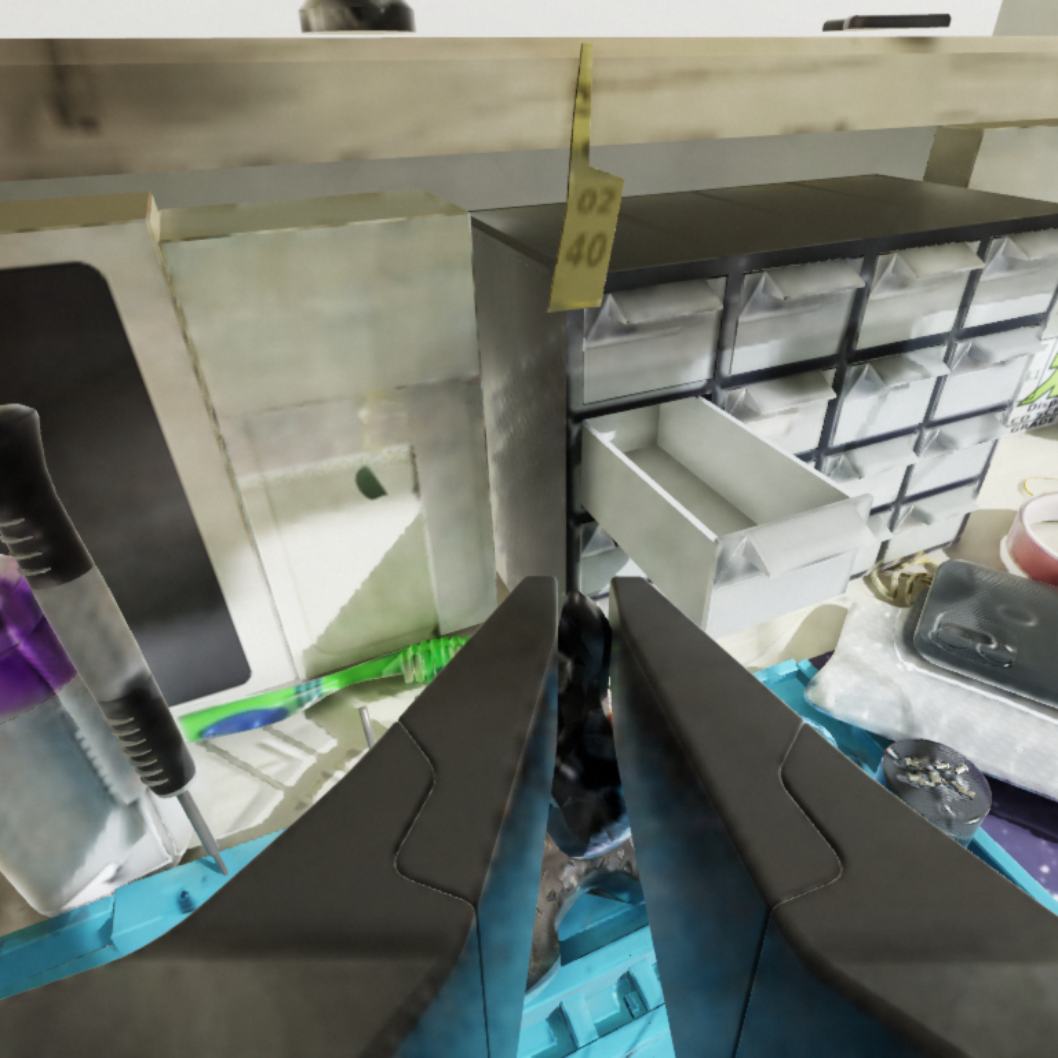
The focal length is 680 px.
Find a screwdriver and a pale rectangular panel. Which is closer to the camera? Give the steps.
Screwdriver: pixel (120, 689), depth ≈ 15.1 cm
Pale rectangular panel: pixel (307, 365), depth ≈ 20.4 cm
Depths: 15.1 < 20.4
Closer: screwdriver
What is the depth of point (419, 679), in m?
0.256
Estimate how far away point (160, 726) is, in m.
0.159
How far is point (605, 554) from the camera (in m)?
0.235
